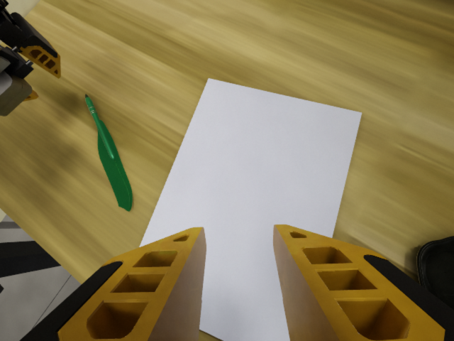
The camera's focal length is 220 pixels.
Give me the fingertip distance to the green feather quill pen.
0.278 m
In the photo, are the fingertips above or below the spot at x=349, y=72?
Below
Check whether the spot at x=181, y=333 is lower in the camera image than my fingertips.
Yes
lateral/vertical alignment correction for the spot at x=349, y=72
Right by 0.158 m / up by 0.037 m
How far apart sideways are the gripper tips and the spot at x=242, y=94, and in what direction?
Right by 0.014 m
